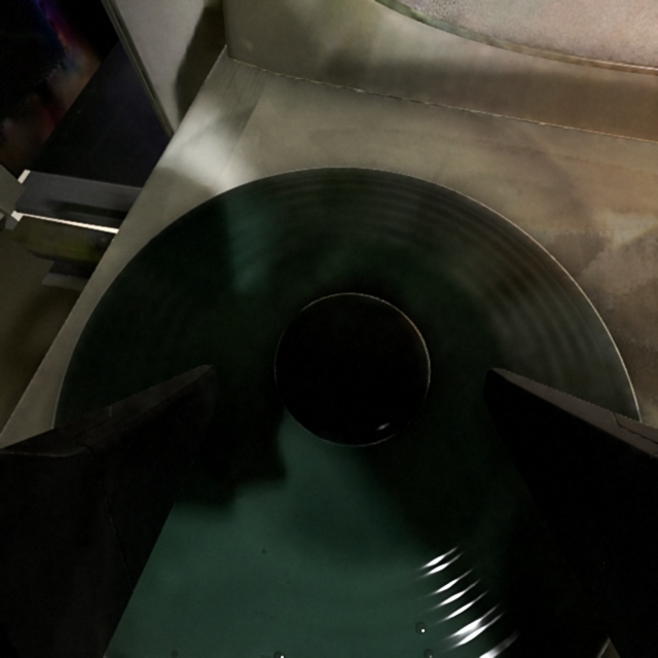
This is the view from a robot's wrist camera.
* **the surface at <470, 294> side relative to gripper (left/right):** right
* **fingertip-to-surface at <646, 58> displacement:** right: 16.2 cm, up: 12.6 cm and forward: 12.9 cm
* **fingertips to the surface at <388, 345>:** right: 1.3 cm, up: 0.8 cm and forward: 1.1 cm
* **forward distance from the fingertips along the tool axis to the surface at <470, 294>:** 4.7 cm
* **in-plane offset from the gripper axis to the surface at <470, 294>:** right: 5.4 cm and up: 1.7 cm
